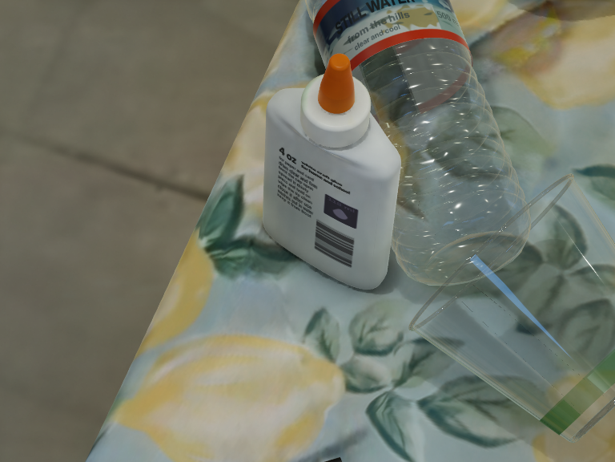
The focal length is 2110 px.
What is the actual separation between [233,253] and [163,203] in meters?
0.885

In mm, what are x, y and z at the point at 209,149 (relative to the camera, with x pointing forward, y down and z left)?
(1856, -71, 86)

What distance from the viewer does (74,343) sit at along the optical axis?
1.756m

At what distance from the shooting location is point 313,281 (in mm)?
941

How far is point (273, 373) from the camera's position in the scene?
0.918 m

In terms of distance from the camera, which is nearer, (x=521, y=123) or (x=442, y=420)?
(x=442, y=420)

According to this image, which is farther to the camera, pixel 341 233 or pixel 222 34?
pixel 222 34

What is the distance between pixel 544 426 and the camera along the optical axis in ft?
2.986

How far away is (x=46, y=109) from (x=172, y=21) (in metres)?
0.147

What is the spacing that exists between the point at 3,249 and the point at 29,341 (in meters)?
0.092

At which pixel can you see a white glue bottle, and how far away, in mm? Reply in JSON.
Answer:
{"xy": [348, 185], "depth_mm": 870}

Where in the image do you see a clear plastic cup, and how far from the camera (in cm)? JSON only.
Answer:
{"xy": [509, 287], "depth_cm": 85.4}

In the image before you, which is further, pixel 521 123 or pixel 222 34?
pixel 222 34

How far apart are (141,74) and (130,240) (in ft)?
0.560

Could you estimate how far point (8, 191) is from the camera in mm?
1827

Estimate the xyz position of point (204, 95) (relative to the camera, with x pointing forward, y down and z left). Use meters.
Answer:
(1.885, -0.121, 0.092)

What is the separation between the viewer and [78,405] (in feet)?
5.667

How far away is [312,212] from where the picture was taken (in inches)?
35.64

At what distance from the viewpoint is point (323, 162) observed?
2.844ft
